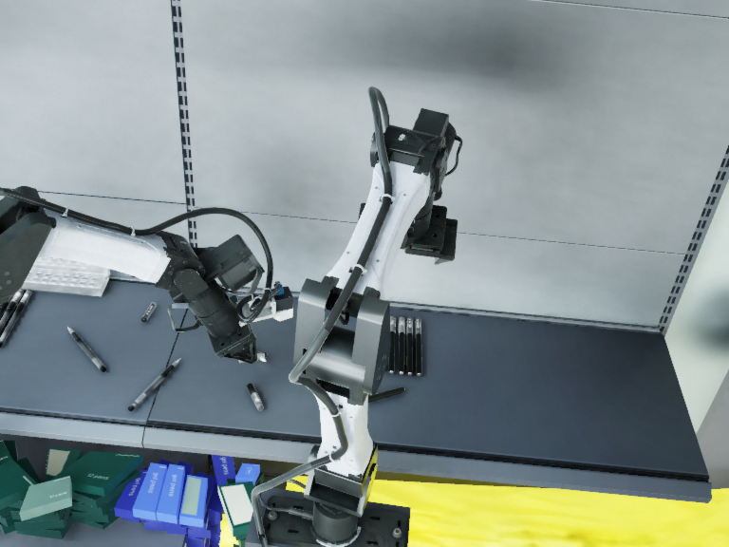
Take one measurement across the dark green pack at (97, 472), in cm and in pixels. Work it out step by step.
Physical size ≈ 9.0 cm
Edges: (96, 494), (98, 452)
Size in the image = √((98 − 96)² + (494 − 452)²) = 42 px
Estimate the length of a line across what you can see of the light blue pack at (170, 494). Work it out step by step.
Physical size ≈ 12.0 cm
Edges: (166, 522), (175, 465)
Size in the image = √((175 − 166)² + (522 − 465)²) = 58 px
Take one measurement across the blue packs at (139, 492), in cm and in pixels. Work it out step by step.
Physical size ≈ 11.2 cm
Edges: (133, 521), (146, 467)
Size in the image = √((146 − 133)² + (521 − 467)²) = 56 px
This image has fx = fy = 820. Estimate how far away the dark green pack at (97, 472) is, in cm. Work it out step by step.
Distance from the camera = focal length × physical size ÷ size in the image = 820 × 9.0 ÷ 42 = 175.7 cm
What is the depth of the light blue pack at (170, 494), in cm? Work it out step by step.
Distance from the camera = focal length × physical size ÷ size in the image = 820 × 12.0 ÷ 58 = 169.7 cm
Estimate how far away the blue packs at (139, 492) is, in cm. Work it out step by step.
Distance from the camera = focal length × physical size ÷ size in the image = 820 × 11.2 ÷ 56 = 164.0 cm
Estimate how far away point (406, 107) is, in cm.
132.6
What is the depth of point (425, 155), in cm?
92.4
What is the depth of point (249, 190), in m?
1.442
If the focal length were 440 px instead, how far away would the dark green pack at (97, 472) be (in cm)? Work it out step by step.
Distance from the camera = focal length × physical size ÷ size in the image = 440 × 9.0 ÷ 42 = 94.3 cm
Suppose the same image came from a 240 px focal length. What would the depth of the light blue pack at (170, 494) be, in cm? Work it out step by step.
Distance from the camera = focal length × physical size ÷ size in the image = 240 × 12.0 ÷ 58 = 49.7 cm
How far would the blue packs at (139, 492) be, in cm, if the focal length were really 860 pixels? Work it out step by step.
Distance from the camera = focal length × physical size ÷ size in the image = 860 × 11.2 ÷ 56 = 172.0 cm
